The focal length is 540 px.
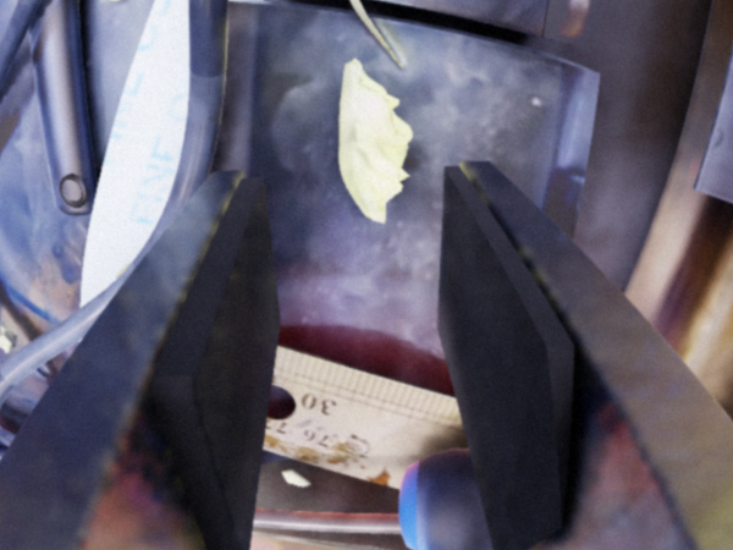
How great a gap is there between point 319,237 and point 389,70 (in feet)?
0.112

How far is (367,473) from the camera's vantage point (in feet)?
0.393

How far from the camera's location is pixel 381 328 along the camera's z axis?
0.115 m

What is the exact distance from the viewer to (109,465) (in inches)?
1.00

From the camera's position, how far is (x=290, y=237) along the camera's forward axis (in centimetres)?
10.1

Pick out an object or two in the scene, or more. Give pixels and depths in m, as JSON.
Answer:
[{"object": "screwdriver", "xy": [437, 522], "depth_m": 0.093}]

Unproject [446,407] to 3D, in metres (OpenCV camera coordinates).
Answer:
(0.016, 0.027, 0.108)

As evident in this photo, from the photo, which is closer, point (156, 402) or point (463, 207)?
point (156, 402)

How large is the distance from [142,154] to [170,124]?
0.011 m

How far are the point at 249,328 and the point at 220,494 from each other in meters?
0.019

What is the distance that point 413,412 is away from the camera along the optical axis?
110 millimetres

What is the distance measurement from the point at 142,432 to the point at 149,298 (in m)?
0.013

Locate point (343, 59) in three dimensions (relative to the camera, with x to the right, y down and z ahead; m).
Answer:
(-0.004, -0.037, 0.088)

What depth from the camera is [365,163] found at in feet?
0.272

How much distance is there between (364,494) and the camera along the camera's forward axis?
136 mm

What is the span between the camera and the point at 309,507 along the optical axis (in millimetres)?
131

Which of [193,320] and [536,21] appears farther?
[536,21]

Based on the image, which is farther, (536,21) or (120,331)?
(536,21)
